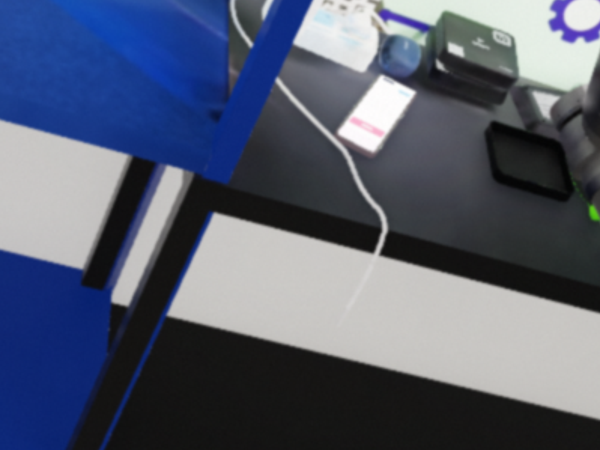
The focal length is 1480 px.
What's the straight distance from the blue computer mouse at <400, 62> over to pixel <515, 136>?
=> approx. 0.18 m
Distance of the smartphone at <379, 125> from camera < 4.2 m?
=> yes
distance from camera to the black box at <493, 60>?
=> approx. 1.93 m
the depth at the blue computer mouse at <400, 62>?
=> approx. 1.94 m
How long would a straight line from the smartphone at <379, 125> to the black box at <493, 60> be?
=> approx. 0.20 m
